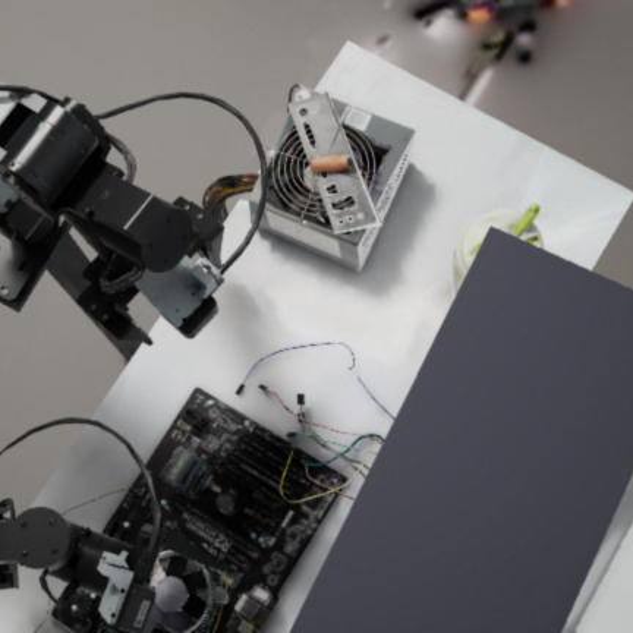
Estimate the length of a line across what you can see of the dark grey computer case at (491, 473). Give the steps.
Physical size ~ 17.6 cm
Edge pixels: (392, 424), (606, 530)
Apparent size = sqrt((606 - 392)**2 + (530 - 424)**2) = 239 px
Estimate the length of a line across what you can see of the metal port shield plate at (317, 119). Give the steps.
Physical size ~ 16.7 cm
Edge pixels: (310, 98), (358, 229)
Apparent size = sqrt((358 - 310)**2 + (229 - 98)**2) = 140 px
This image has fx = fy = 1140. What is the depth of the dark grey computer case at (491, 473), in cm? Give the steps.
Depth = focal length * physical size / apparent size = 1140 * 17.6 / 239 = 83.9 cm
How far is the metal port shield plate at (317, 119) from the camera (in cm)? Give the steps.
Depth = focal length * physical size / apparent size = 1140 * 16.7 / 140 = 136.0 cm
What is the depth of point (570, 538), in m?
0.851
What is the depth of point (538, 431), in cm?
87.2
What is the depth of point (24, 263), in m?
1.395
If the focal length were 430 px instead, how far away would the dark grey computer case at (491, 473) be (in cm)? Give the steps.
Depth = focal length * physical size / apparent size = 430 * 17.6 / 239 = 31.7 cm
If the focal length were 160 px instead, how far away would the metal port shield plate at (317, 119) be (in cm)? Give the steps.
Depth = focal length * physical size / apparent size = 160 * 16.7 / 140 = 19.1 cm
